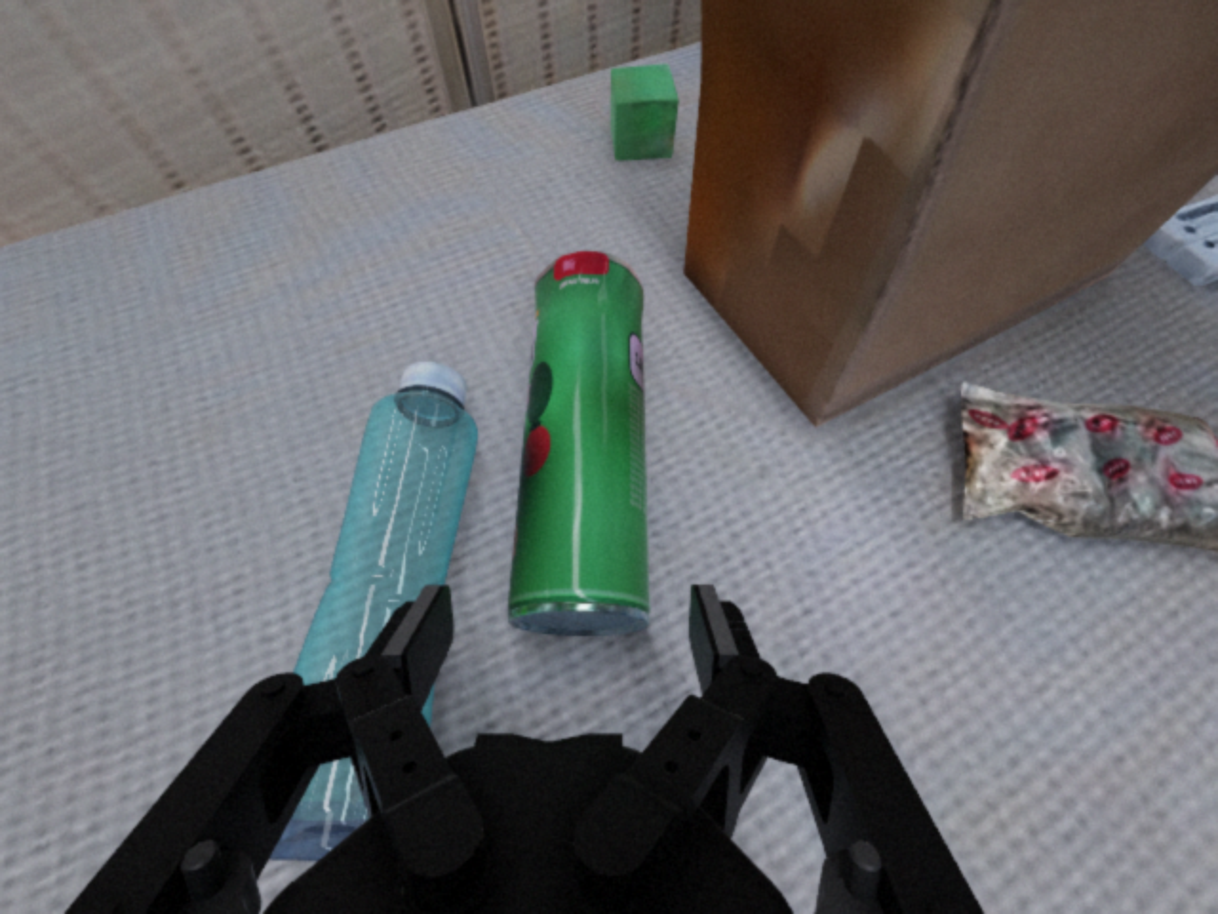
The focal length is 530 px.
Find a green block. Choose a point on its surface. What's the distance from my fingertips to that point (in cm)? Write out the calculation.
Where the fingertips would meet: pixel (571, 603), depth ≈ 17.7 cm
Green block: pixel (648, 98), depth ≈ 42.3 cm
Ahead = object depth − fingertip depth = 42.3 − 17.7 = 24.6 cm
Right of the fingertips ≈ 4.4 cm
Down from the fingertips ≈ -33.8 cm
Straight-line distance = √(ahead² + right² + down²) = √(24.6² + 4.4² + (-33.8)²) = 42.0 cm
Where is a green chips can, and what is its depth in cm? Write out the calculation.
Location: (592, 303)
Opposite edges: (579, 251), (579, 635)
Span in pixels = 635 − 251 = 384 px
Physical span ≈ 21.3 cm
Distance = focal length × physical span / span in pixels = 530 × 21.3 / 384 = 29.4 cm
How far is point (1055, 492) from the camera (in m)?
0.288
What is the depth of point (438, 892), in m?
0.077
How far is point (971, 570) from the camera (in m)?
0.292
